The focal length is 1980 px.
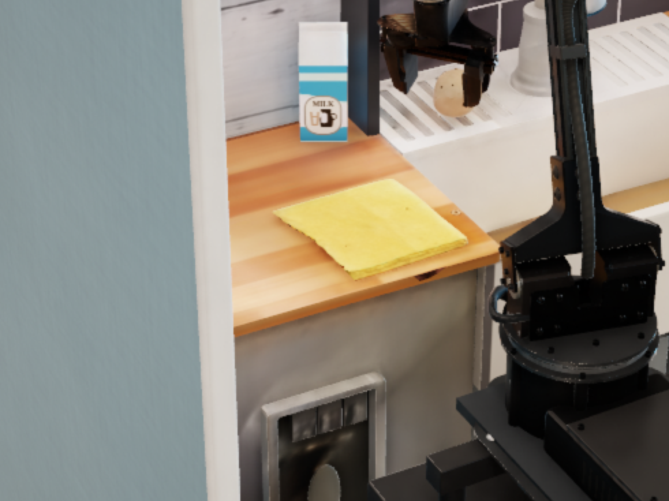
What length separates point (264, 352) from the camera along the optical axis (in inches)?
58.46

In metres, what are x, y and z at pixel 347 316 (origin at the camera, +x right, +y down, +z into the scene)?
(0.010, 0.050, 1.505)

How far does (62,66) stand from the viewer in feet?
3.39

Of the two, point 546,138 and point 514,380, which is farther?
point 546,138

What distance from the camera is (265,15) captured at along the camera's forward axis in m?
1.64

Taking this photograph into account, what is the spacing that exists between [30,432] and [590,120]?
42.7 centimetres

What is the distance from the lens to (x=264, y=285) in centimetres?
149.4

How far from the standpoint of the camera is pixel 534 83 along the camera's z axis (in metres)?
1.74

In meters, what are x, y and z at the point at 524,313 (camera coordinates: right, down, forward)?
(0.121, 0.040, 1.254)

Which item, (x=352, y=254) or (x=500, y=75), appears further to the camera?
(x=500, y=75)

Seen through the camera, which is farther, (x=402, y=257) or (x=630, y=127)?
(x=630, y=127)

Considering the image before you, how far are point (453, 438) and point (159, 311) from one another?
2.230 ft

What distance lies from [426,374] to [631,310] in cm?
33.0

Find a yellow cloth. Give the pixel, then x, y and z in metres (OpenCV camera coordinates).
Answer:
[389,219], at (0.044, -0.025, 1.559)

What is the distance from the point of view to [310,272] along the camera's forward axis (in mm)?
1509

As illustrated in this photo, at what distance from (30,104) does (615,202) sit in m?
0.80

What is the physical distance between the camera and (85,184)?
1049 mm

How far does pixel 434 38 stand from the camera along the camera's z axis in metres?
1.57
